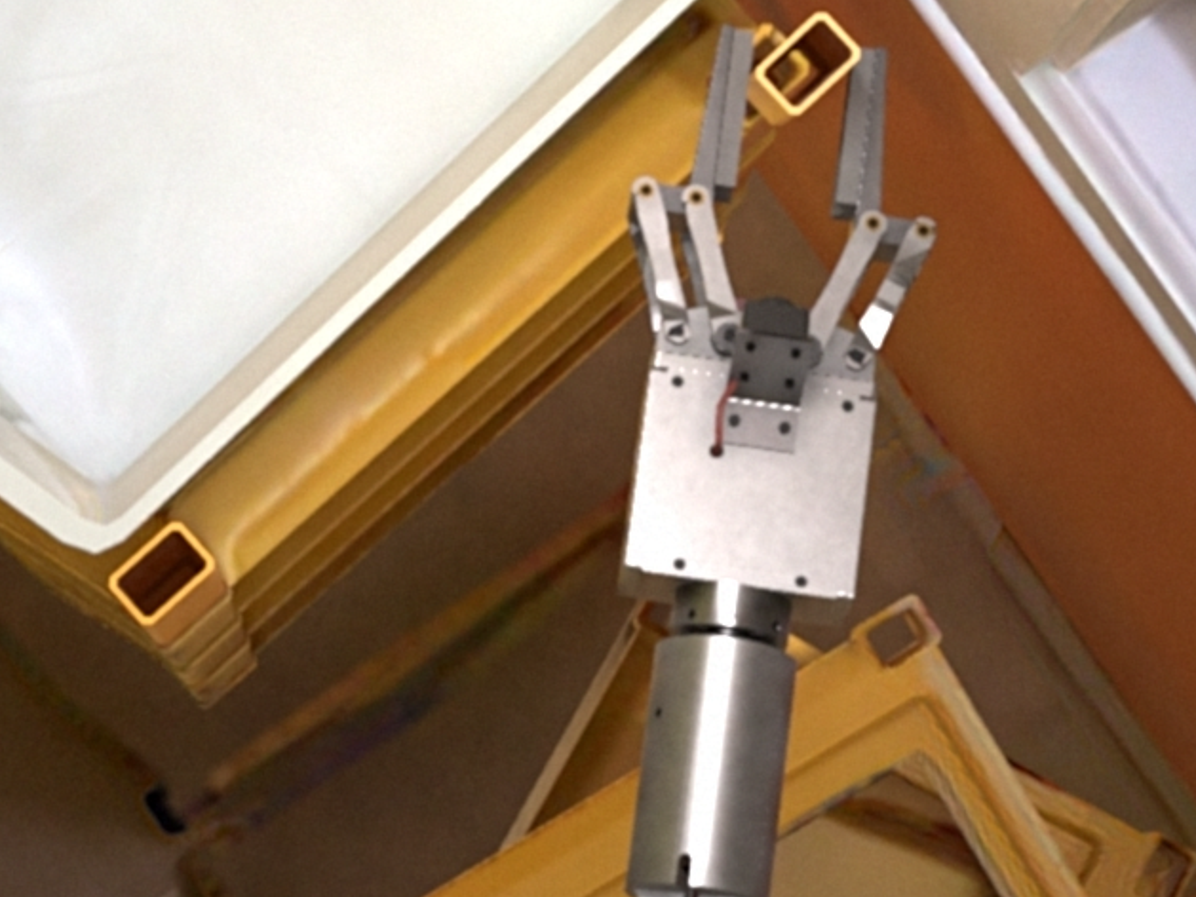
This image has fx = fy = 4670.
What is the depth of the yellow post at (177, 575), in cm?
165.4
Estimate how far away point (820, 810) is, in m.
2.217
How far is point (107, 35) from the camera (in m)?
1.817
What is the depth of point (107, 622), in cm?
223.8
